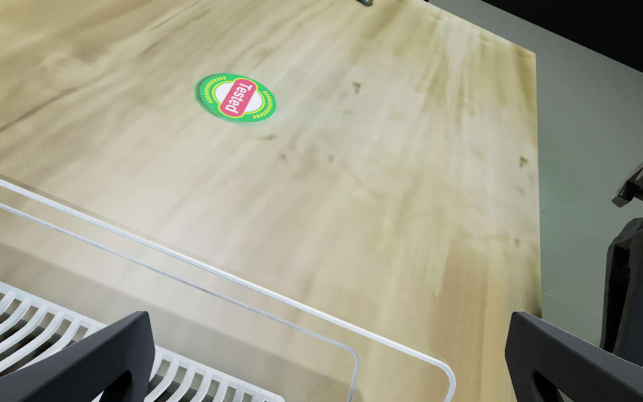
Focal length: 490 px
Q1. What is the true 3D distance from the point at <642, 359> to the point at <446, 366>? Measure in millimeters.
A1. 92

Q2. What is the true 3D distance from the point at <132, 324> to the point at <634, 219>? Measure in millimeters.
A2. 201

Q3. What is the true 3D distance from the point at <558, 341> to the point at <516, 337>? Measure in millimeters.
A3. 21

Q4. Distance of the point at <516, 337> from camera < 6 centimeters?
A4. No.

